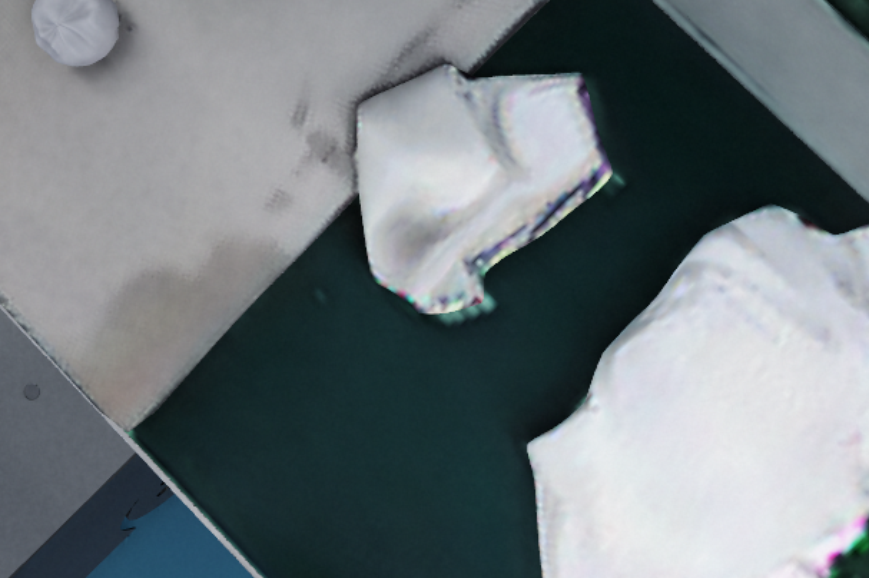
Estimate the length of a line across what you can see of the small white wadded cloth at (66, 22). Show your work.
True size ≈ 3.8 cm
Opposite edges: (33, 22), (118, 22)
Size in pixels = 118 − 33 = 85 px
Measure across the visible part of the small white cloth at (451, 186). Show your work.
True size ≈ 11.2 cm
Opposite edges: (359, 200), (609, 164)
Size in pixels = √((609 − 359)² + (200 − 164)²) = 253 px
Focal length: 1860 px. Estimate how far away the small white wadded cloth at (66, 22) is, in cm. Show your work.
Distance = focal length × true size / size in pixels = 1860 × 3.8 / 85 = 83.2 cm
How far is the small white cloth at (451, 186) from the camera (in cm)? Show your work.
Distance = focal length × true size / size in pixels = 1860 × 11.2 / 253 = 82.3 cm
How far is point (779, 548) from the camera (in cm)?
79.0
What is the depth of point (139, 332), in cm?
85.7
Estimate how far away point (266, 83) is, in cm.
85.2
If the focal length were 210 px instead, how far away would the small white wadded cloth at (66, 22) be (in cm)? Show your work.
Distance = focal length × true size / size in pixels = 210 × 3.8 / 85 = 9.4 cm
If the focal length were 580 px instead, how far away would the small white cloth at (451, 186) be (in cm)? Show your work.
Distance = focal length × true size / size in pixels = 580 × 11.2 / 253 = 25.7 cm
